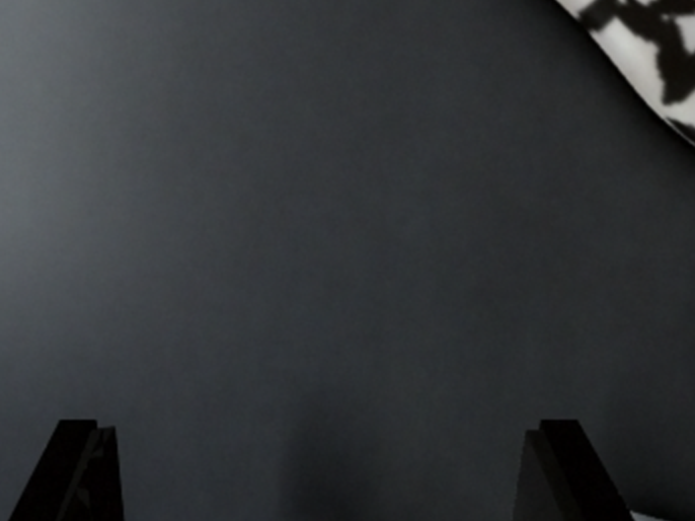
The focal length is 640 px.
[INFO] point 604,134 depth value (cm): 18.6
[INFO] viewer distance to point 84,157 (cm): 17.7
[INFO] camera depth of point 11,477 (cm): 18.4
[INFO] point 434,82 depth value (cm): 18.2
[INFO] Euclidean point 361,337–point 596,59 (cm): 10.5
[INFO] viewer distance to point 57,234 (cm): 17.9
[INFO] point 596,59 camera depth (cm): 18.4
